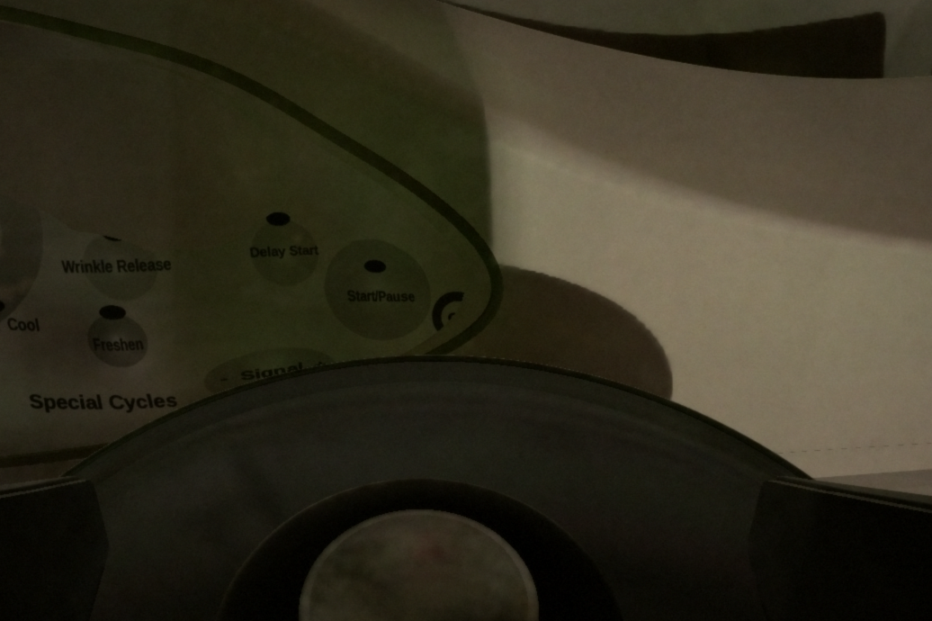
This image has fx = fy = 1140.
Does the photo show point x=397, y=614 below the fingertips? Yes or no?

yes

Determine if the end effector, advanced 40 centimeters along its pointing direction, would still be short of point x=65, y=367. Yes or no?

no

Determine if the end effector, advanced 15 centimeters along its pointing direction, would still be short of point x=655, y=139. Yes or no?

yes

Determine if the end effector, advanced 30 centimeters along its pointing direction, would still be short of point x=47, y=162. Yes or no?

no

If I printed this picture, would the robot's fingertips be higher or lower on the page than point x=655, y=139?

lower

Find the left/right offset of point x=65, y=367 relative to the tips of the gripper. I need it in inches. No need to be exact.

4 inches to the left

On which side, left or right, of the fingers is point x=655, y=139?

right

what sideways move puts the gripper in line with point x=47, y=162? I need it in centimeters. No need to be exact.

11 centimeters to the left

